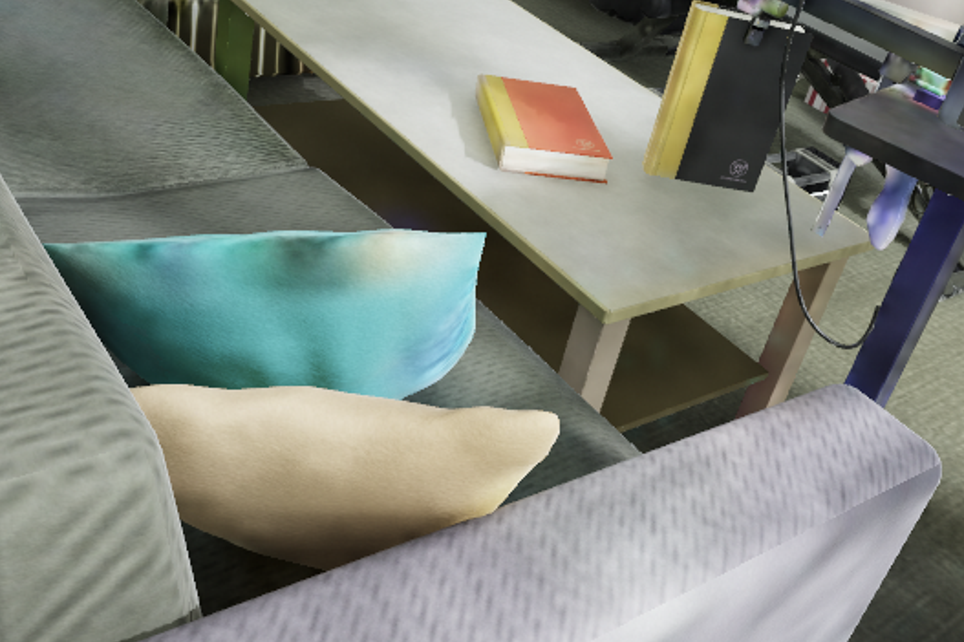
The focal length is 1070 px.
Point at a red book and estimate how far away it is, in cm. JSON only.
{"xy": [522, 112], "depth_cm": 156.2}
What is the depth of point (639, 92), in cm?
186.1
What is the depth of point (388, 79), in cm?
165.7
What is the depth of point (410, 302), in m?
0.804
